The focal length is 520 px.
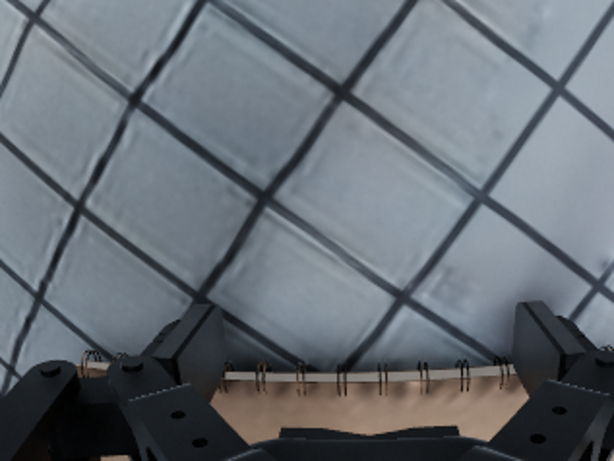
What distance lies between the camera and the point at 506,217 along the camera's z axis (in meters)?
0.136

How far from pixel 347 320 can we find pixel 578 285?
7.0cm

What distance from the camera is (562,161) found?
0.429 feet

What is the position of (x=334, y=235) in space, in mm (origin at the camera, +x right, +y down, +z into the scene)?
(8, 1, 143)

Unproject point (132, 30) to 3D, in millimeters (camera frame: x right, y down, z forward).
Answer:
(-53, -57, 137)

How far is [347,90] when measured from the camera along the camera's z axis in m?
0.134

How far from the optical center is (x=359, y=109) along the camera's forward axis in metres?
0.135

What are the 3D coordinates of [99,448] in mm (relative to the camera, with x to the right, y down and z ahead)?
(-47, 48, 102)

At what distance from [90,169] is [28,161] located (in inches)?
0.98

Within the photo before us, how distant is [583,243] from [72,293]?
16.1cm

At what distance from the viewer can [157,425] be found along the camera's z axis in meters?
0.077

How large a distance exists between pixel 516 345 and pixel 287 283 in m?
0.068

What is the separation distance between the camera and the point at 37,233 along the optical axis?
0.511 feet

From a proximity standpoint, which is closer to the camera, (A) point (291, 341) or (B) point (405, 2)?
(B) point (405, 2)

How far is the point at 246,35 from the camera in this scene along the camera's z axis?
13.4cm

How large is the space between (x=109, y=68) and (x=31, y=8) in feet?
0.124

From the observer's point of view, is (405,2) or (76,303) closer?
(405,2)

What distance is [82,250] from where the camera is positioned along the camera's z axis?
0.508ft

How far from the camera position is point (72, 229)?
154 mm

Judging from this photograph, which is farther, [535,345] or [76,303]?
[76,303]

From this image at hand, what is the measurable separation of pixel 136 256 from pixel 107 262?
1.1 cm
